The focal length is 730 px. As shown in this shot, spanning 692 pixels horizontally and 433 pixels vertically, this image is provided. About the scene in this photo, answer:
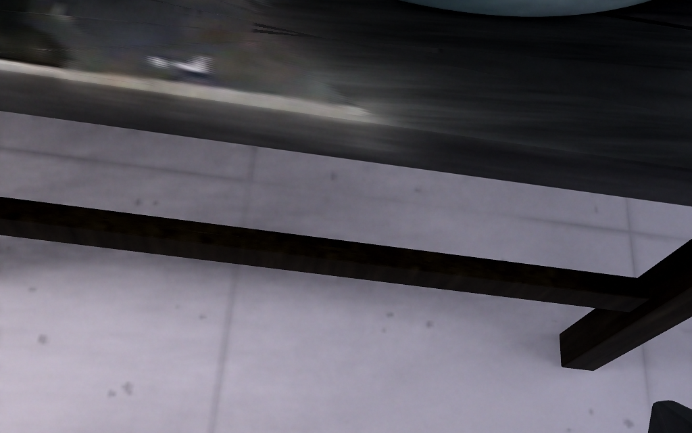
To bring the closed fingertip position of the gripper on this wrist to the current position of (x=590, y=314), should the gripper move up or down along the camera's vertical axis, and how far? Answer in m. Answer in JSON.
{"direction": "down", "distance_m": 0.090}

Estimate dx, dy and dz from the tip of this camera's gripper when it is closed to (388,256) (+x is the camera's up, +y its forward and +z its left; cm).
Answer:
(-0.6, 67.4, -4.4)

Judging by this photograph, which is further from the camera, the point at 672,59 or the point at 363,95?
the point at 672,59

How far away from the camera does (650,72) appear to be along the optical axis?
354mm

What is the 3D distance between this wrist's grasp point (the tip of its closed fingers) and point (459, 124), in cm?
22.9

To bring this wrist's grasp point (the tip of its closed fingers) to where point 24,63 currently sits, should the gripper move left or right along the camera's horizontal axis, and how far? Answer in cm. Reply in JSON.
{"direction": "left", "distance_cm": 13.8}

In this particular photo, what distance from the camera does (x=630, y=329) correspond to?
0.86 m

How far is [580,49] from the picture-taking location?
13.93 inches

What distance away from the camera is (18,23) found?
0.31 meters

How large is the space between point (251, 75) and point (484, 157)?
11.3 cm

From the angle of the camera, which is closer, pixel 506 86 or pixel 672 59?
pixel 506 86

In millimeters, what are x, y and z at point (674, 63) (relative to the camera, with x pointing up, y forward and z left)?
(75, 358, -162)

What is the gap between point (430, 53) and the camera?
0.34 m

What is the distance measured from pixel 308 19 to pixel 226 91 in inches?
2.22

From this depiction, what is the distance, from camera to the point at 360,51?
0.33 meters

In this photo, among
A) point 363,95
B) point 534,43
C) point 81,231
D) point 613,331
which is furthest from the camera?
point 613,331

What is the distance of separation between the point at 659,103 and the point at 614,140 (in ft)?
0.11

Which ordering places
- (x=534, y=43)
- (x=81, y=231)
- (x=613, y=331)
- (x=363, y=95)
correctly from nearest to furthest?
(x=363, y=95)
(x=534, y=43)
(x=81, y=231)
(x=613, y=331)

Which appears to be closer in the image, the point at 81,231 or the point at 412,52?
the point at 412,52

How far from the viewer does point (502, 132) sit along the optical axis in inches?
12.81

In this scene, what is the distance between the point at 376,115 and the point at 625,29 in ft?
0.47

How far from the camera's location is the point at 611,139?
33.3 centimetres

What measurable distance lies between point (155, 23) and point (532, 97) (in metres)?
0.17

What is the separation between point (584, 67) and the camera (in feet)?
1.15

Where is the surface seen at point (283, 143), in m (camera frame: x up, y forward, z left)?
(0.034, 0.338, 0.029)

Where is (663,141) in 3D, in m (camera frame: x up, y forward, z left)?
(0.035, 0.336, -0.147)

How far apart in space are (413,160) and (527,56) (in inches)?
2.92
